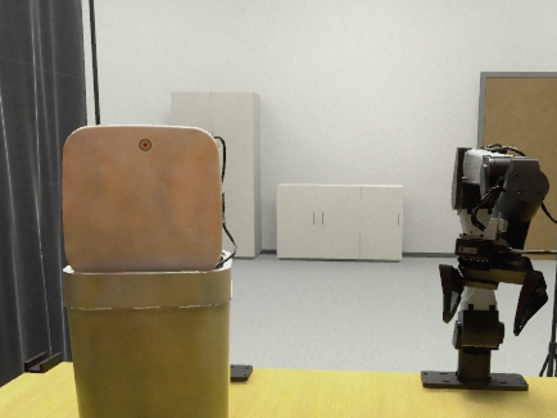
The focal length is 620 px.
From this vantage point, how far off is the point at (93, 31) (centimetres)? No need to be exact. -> 253
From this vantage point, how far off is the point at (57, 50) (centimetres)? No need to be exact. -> 228
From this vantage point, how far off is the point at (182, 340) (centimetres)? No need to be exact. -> 81
